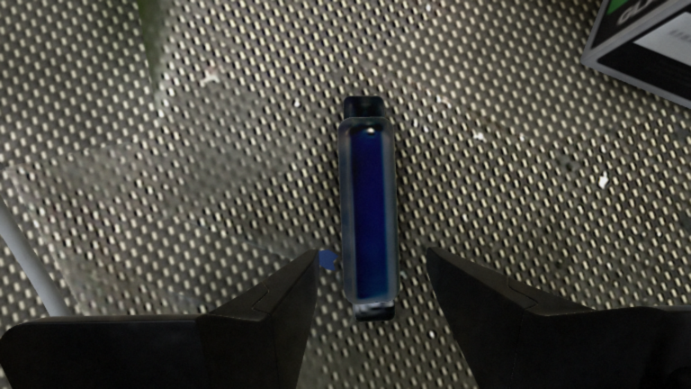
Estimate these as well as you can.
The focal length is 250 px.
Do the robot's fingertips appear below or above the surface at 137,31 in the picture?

below

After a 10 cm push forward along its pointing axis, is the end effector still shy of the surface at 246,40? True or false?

false

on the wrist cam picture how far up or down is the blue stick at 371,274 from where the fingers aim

1.1 cm down

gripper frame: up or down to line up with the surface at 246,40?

up

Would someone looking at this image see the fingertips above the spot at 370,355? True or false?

true

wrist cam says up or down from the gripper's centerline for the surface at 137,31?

up

